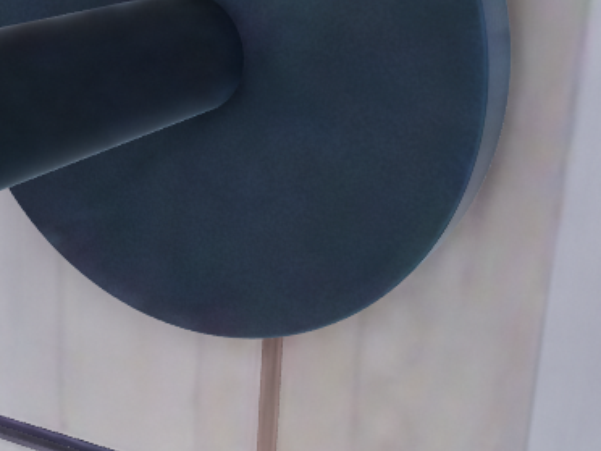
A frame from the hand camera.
In terms of depth, which comes first from the camera: point x=511, y=34 or point x=257, y=367?
1. point x=511, y=34 2. point x=257, y=367
Answer: 1.
How much further away from here is point x=99, y=385 than point x=580, y=167?
1. 0.386 metres 2. 0.181 metres 3. 0.085 metres
Answer: 2.
I want to know how far point x=262, y=269 is from the camera.
1. 1.323 metres 2. 0.646 metres 3. 0.315 metres 4. 0.154 metres
Answer: 2.
What's the camera's distance to point x=385, y=374?
1. 0.425 metres 2. 0.165 metres 3. 0.265 metres 4. 0.684 metres
Answer: 4.
Judge whether point x=367, y=41 lies more than 0.3 metres away from the camera.
1. No 2. Yes
Answer: 2.
